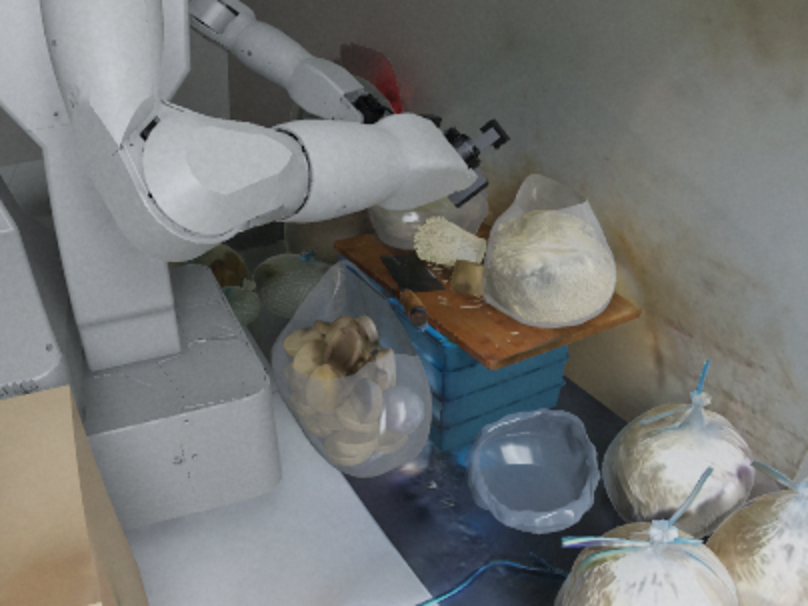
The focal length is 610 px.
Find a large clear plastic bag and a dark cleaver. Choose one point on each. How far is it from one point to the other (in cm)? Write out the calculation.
Large clear plastic bag: at (557, 269), depth ≈ 91.1 cm
Dark cleaver: at (417, 279), depth ≈ 112.7 cm
Gap in the image plane ≈ 21.9 cm
Depth gap = 112.7 - 91.1 = 21.6 cm
Total distance = √(gap in the image plane² + depth gap²) = √(21.9² + 21.6²) = 30.8 cm
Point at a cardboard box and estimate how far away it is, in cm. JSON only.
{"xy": [39, 461], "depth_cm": 50.9}
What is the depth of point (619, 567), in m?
0.628
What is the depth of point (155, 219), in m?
0.427
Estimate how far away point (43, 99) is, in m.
0.650
